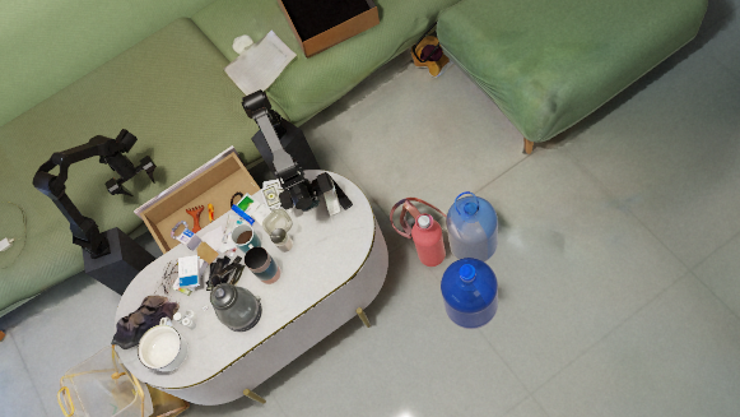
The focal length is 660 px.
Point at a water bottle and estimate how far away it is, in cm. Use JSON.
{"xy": [465, 214], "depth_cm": 242.8}
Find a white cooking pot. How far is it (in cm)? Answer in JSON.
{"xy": [152, 352], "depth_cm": 216.8}
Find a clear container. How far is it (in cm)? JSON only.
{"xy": [93, 374], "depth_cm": 239.8}
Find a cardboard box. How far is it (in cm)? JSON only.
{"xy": [320, 12], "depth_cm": 276.8}
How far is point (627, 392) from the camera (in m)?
2.401
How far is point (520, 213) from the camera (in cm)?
274.0
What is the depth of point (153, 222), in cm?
253.4
